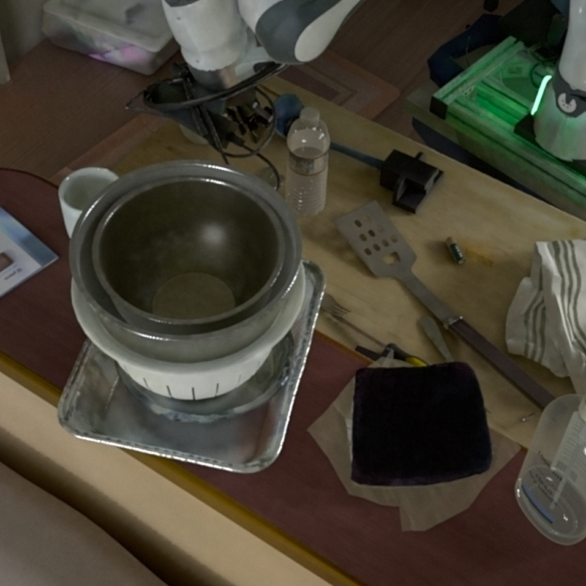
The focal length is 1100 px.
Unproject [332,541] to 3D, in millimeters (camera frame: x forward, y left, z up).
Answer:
(1239, -45, -281)

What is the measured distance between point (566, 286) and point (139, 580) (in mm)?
761

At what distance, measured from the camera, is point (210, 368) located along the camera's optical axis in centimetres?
118.2

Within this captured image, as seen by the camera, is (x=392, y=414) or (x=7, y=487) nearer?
(x=392, y=414)

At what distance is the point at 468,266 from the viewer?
170.4 centimetres

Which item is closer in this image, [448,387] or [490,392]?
[448,387]

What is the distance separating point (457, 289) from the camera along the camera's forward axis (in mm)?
1676

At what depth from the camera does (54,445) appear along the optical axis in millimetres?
1695

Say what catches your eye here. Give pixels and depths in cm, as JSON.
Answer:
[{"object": "slotted metal spatula", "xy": [479, 343], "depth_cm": 158.3}, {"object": "white plastic colander", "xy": [210, 380], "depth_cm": 123.8}, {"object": "clear pump bottle", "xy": [549, 488], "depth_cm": 117.9}, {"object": "black block", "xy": [410, 184], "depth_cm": 175.8}]

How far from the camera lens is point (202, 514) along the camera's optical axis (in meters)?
1.524

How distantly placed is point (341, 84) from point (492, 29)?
1225mm

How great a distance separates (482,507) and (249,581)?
1.513ft

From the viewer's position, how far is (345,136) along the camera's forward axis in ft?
6.160

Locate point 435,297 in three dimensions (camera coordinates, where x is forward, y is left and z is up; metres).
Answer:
(1.658, -0.216, -0.006)

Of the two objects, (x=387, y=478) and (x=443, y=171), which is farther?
(x=443, y=171)

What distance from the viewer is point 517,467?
1305mm

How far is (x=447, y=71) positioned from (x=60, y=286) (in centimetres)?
93.4

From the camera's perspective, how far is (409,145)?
186.8 centimetres
